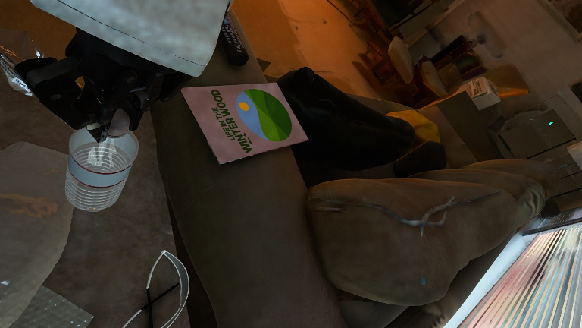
How far is the sofa back cushion seen at [362, 257] to the black remote control seen at [236, 45] (m)?
0.467 m
How far is the surface at [158, 263] to the clear glasses seen at [183, 285] (m)?
0.056 m
How far is the clear plastic water bottle seen at [89, 189] to the surface at [158, 11] (m)?
0.299 m
How far is the surface at [368, 175] to the surface at [102, 225] (m)?
0.997 m
How far is the surface at [400, 222] to the surface at [255, 315] (m)?
0.245 m
Next: the clear plastic water bottle seen at [89, 189] or the black remote control seen at [236, 45], which is closer to the camera?
the clear plastic water bottle
Which is closer: the surface at [158, 263], the surface at [400, 222]?
the surface at [400, 222]
